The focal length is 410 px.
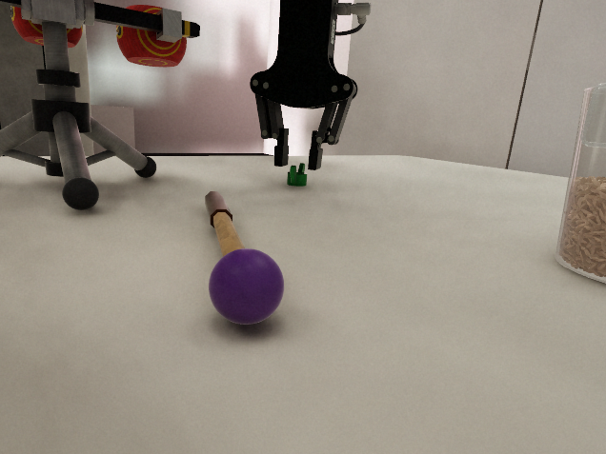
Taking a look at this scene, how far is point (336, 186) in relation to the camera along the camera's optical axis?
0.387 metres

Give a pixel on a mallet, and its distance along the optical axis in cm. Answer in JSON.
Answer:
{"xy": [234, 288], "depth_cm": 10.7}

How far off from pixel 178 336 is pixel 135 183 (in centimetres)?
25.1

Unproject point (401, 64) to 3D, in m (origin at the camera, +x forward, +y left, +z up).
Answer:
(0.834, -0.198, 0.327)

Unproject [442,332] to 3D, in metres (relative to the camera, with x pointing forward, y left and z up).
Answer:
(0.124, -0.042, -0.032)

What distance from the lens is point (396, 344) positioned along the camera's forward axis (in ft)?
0.378

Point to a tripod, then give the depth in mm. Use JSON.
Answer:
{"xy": [76, 121], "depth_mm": 269}

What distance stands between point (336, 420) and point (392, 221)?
190 millimetres

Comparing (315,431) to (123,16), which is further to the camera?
(123,16)

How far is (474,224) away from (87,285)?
0.756 ft

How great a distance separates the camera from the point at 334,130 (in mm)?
345

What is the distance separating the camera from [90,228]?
0.199 metres

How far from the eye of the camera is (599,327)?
0.445 feet

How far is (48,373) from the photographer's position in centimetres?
9.0

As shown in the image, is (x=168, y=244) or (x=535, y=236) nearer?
(x=168, y=244)

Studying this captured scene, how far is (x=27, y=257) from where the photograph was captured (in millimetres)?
156

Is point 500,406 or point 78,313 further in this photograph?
point 78,313

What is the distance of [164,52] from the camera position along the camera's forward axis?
0.323 meters

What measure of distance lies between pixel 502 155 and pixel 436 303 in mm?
630
